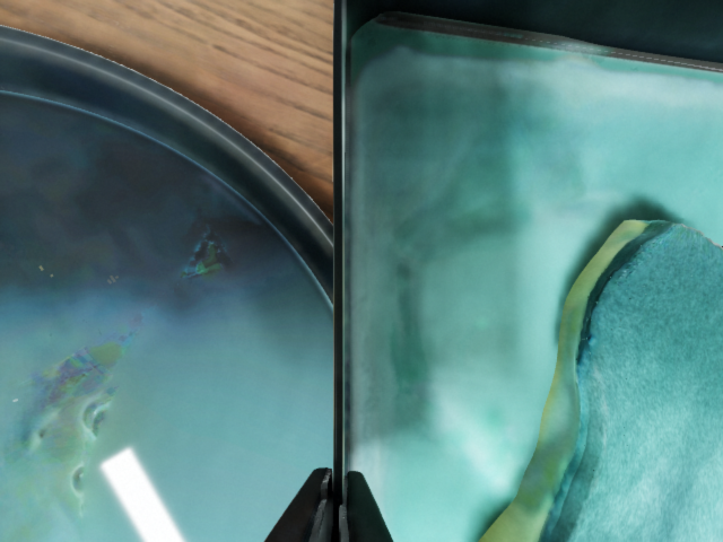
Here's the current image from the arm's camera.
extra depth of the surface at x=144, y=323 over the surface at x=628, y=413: 7 cm.
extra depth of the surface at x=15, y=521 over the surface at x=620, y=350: 5 cm.
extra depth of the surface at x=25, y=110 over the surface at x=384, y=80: 5 cm.
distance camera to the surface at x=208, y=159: 17 cm.
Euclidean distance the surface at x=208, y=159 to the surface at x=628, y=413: 17 cm.
